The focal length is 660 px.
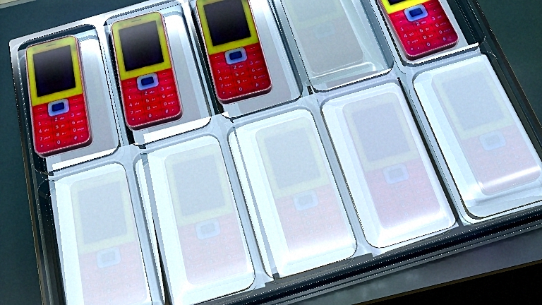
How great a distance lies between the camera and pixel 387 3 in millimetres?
635

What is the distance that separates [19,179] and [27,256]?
0.08 m

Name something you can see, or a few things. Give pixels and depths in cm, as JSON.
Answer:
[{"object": "covered phone", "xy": [389, 166], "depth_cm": 56.6}]

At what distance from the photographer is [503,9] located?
2.167 ft

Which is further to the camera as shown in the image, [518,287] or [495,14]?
[518,287]

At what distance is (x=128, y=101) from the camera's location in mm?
618

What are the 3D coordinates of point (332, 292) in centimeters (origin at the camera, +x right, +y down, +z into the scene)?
(5.2, 12.0, 56.3)

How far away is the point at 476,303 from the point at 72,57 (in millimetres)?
567

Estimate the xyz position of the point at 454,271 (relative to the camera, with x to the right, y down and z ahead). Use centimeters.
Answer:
(15.7, 10.2, 56.0)

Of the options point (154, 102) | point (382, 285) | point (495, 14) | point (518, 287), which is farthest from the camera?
point (518, 287)

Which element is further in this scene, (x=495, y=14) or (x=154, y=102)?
(x=495, y=14)

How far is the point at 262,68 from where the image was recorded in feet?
2.03

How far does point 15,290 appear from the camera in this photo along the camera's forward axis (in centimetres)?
58.9

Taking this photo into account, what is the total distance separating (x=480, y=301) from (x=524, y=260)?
0.954 feet

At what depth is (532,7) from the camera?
25.92 inches

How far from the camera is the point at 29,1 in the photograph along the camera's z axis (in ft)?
2.36

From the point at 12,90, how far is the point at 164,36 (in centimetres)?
17.2

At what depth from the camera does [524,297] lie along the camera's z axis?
826 millimetres
